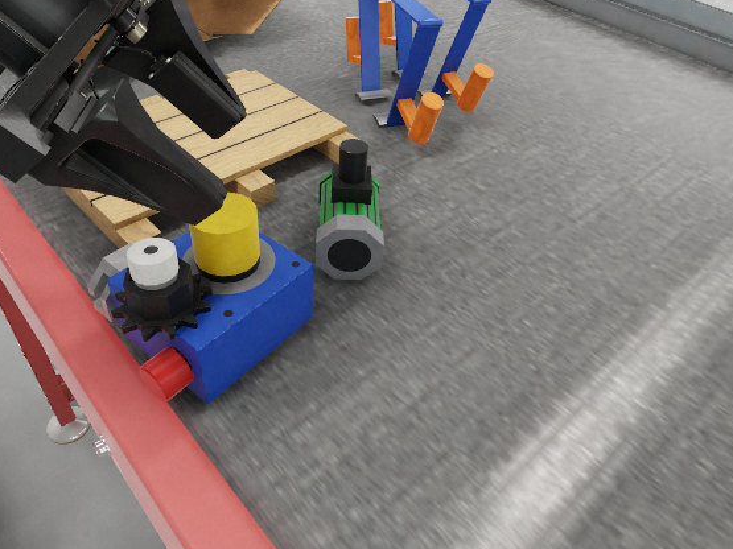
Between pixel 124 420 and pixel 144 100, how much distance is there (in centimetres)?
36.7

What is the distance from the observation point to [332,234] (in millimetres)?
430

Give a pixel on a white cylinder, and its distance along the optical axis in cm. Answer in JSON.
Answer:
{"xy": [147, 264], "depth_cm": 31.7}

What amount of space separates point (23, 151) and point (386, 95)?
53.1 centimetres

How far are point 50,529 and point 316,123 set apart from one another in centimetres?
93.4

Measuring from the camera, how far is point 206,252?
358 mm

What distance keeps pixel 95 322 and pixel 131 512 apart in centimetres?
82.6

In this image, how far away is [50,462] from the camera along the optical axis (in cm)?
115.0

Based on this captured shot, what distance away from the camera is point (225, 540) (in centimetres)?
32.1

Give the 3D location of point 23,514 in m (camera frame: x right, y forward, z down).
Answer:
(-0.625, 1.079, 0.434)

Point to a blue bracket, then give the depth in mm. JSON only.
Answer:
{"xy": [466, 28], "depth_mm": 610}

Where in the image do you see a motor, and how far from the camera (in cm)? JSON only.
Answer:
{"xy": [344, 189], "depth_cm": 44.5}

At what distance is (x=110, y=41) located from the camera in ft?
0.870

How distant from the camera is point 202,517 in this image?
328 millimetres

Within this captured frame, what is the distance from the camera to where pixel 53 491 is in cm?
111.1

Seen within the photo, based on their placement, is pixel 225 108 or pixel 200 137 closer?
pixel 225 108

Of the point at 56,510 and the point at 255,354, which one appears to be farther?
the point at 56,510

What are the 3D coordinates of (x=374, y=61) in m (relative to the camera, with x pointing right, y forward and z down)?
(0.009, 0.673, -0.254)

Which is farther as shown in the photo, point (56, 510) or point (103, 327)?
point (56, 510)

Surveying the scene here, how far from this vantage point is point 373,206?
468 millimetres
